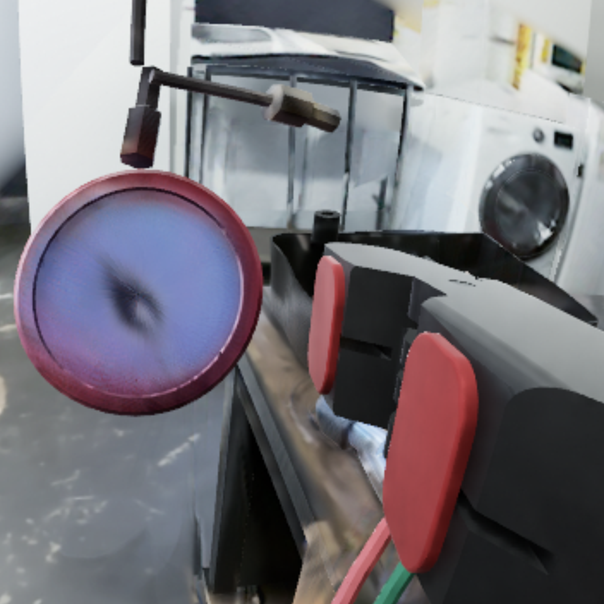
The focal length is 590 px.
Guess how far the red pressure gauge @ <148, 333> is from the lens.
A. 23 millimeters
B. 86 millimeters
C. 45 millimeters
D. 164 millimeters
D. 164 millimeters
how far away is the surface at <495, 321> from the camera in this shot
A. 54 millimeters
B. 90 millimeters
B. 90 millimeters
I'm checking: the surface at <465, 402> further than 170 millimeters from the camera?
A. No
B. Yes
A. No
